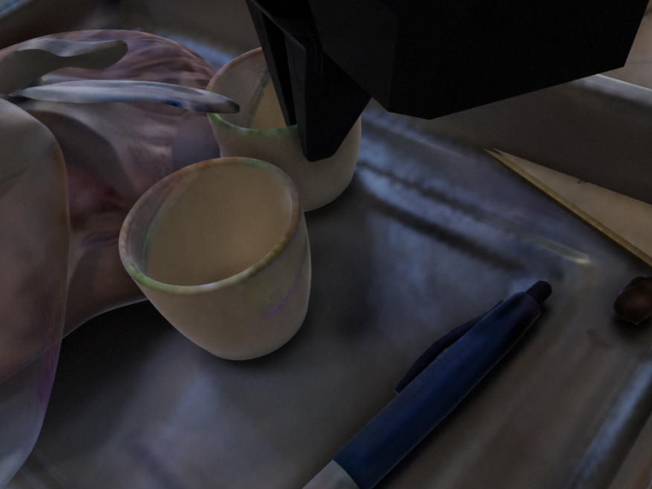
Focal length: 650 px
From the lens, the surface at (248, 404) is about 213 mm away.
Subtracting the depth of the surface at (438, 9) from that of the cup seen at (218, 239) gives 128 mm.
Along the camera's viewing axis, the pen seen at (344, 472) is 178 mm out.
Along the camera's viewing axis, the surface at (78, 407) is 225 mm out.
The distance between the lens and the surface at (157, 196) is 216 mm.
